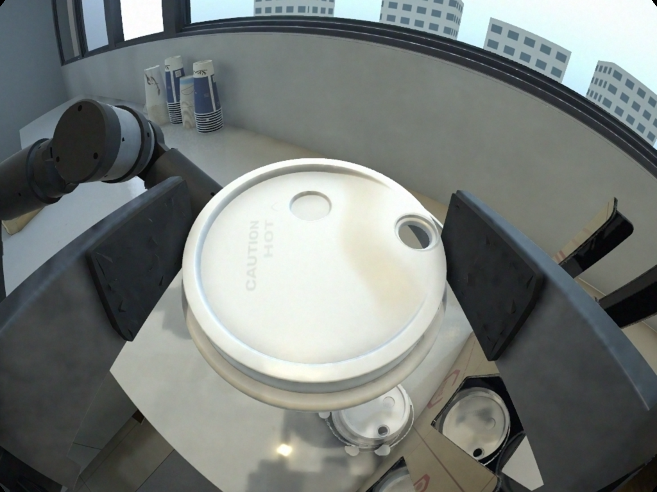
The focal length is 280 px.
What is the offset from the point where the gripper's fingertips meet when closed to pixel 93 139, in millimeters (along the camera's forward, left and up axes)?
(46, 149, 61)

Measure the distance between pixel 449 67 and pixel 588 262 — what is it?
41.7 cm

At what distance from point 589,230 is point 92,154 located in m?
0.349

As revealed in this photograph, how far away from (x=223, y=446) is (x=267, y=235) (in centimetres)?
31.0

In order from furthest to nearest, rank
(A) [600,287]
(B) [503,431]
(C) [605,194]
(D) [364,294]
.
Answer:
(A) [600,287], (C) [605,194], (B) [503,431], (D) [364,294]

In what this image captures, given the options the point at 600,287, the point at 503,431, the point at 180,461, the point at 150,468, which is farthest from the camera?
the point at 150,468

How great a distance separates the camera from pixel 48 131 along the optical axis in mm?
927

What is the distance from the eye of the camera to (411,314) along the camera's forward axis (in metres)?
0.067

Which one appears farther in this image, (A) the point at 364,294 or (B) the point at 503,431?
(B) the point at 503,431

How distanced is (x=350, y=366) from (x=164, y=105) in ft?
3.509

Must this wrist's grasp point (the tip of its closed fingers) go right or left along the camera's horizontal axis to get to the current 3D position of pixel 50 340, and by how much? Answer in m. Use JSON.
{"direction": "left", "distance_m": 0.042}

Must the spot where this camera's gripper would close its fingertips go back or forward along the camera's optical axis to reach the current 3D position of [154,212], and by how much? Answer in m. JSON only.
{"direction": "back", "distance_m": 0.023}

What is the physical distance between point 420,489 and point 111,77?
77.60 inches

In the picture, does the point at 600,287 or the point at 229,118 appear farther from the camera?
the point at 229,118

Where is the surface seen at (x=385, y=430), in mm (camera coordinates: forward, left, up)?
(257, -63, -202)

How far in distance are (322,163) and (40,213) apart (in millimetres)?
894

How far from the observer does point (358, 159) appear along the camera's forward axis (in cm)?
65.2

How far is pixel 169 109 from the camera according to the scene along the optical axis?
0.785m

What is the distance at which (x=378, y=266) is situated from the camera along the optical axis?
76 millimetres

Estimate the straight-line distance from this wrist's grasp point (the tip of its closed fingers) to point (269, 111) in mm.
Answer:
733

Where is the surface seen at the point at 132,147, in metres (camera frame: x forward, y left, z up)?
(0.165, 0.147, 0.074)

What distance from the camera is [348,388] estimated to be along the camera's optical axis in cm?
6.6

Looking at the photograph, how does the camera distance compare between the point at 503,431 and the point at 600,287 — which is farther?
the point at 600,287

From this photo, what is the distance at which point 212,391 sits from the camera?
29.8 cm

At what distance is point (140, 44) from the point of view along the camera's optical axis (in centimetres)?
79.1

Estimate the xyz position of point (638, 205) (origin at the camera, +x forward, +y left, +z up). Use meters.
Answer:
(0.302, -0.613, 0.081)

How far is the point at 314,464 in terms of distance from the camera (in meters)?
0.251
